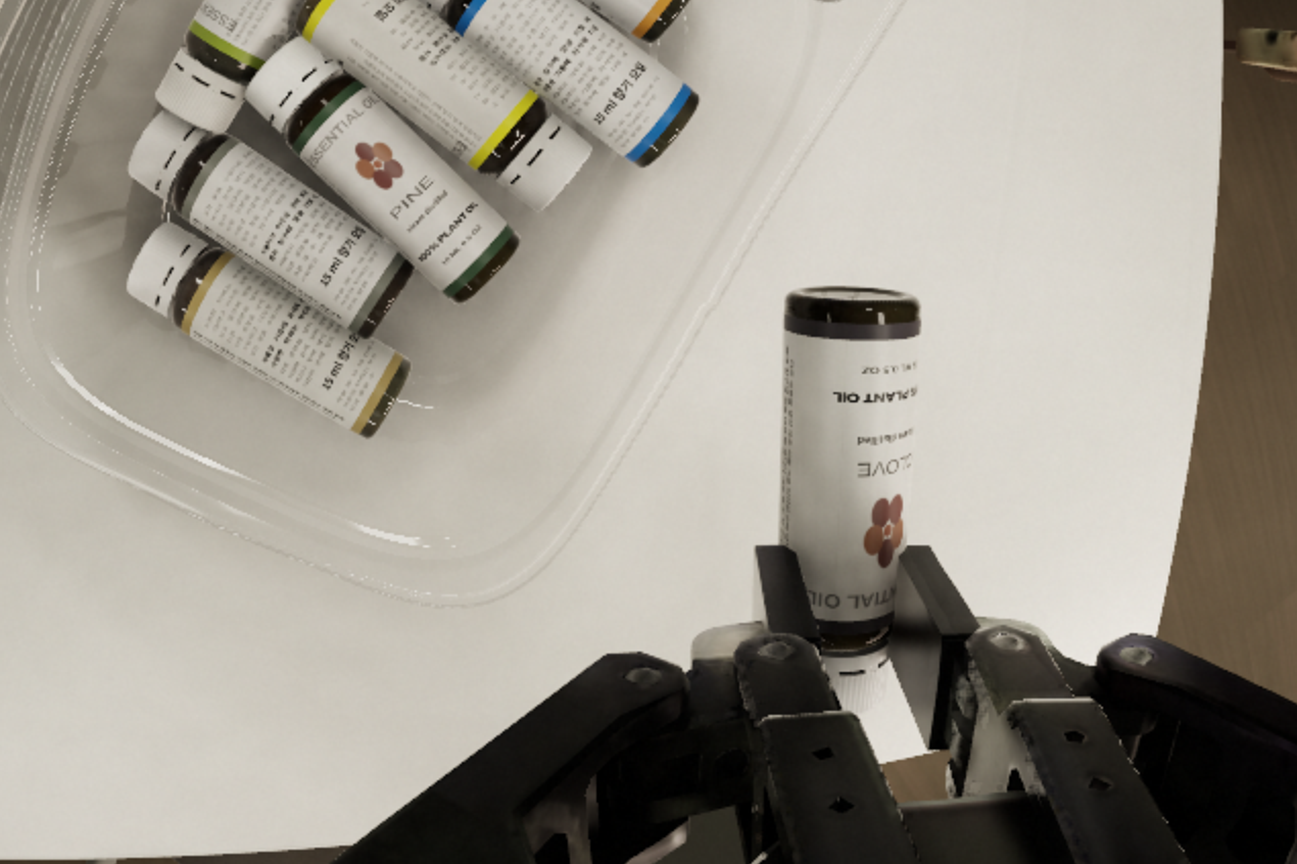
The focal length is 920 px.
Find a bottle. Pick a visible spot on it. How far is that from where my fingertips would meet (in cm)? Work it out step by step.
Where the fingertips would meet: pixel (840, 593), depth ≈ 17.1 cm
Bottle: pixel (842, 452), depth ≈ 15.2 cm
Forward = object depth − fingertip depth = 15.2 − 17.1 = -1.9 cm
Right of the fingertips ≈ -0.2 cm
Down from the fingertips ≈ -2.6 cm
Distance = √(forward² + right² + down²) = √((-1.9)² + (-0.2)² + (-2.6)²) = 3.2 cm
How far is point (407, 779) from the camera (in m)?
0.297
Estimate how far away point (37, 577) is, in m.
0.240
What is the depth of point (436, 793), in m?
0.093
